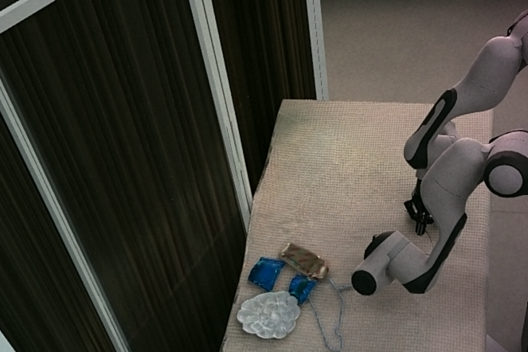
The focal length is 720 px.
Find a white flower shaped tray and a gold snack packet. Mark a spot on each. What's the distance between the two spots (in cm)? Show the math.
White flower shaped tray: at (278, 307), depth ≈ 210.4 cm
Gold snack packet: at (314, 268), depth ≈ 214.4 cm
Gap across the image ≈ 15.3 cm
Depth gap = 214.4 − 210.4 = 4.0 cm
Total distance = √(gap across the image² + depth gap²) = √(15.3² + 4.0²) = 15.8 cm
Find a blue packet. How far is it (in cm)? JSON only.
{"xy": [266, 267], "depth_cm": 219.9}
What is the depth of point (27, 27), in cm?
156.8
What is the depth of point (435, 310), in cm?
200.7
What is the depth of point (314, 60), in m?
3.094
